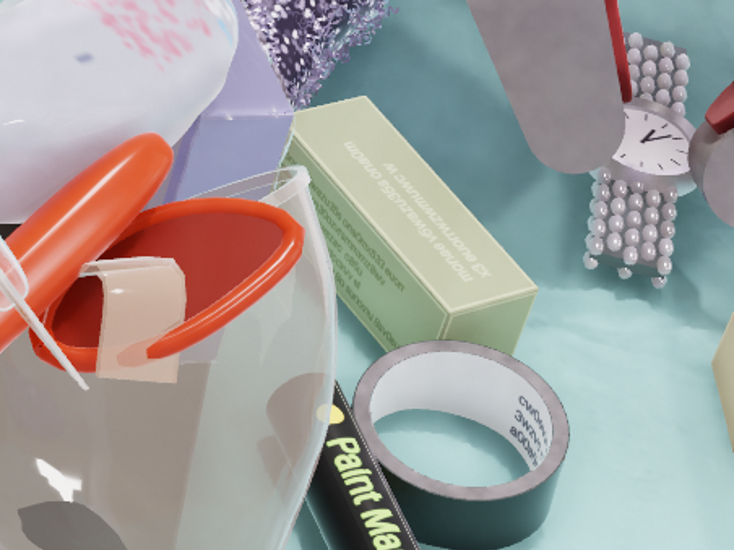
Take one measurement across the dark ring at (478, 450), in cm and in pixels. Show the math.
Physical size ~ 4.1 cm
Endpoints: (424, 340), (522, 540)
Size in pixels = sqrt((522 - 424)**2 + (540 - 340)**2) = 223 px
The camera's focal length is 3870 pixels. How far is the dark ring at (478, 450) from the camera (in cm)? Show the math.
Depth = focal length * physical size / size in pixels = 3870 * 4.1 / 223 = 71.2 cm
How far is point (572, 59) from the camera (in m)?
0.728
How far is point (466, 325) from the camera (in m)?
0.699
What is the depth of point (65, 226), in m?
0.566
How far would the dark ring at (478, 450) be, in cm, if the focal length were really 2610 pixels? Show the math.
Depth = focal length * physical size / size in pixels = 2610 * 4.1 / 223 = 48.0 cm
